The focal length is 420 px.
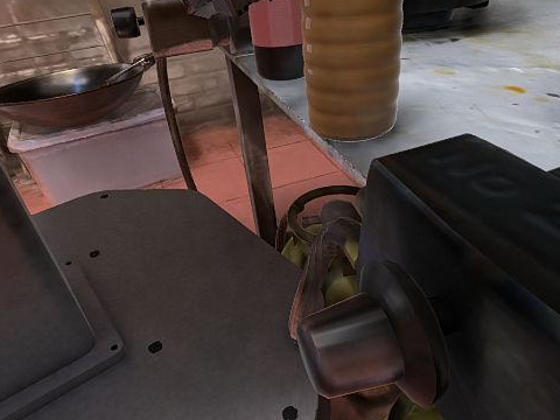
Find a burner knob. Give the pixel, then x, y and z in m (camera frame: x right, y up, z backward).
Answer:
[352,350], at (0.017, -0.032, -0.094)

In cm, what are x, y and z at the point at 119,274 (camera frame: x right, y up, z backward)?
(-18.2, -7.4, -48.2)

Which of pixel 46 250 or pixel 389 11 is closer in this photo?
pixel 389 11

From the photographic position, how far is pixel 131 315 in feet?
1.40

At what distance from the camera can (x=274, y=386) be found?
0.34 m

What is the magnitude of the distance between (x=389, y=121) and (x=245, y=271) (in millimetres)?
226

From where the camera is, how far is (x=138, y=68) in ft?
4.76

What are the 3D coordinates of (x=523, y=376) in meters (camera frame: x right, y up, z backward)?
(0.050, -0.034, -0.084)

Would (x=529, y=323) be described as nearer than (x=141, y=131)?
Yes

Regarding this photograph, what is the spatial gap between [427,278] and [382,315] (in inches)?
0.91

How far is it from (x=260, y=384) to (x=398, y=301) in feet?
0.92

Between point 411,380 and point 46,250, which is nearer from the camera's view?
point 411,380

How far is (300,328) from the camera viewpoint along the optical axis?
101 millimetres

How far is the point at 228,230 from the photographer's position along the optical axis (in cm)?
53.1

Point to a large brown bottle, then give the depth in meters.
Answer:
[351,88], 0.307 meters

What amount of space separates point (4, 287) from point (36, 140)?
3.658 ft

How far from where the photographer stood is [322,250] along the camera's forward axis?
0.27 meters

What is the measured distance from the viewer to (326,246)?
267mm

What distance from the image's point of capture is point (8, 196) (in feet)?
0.97
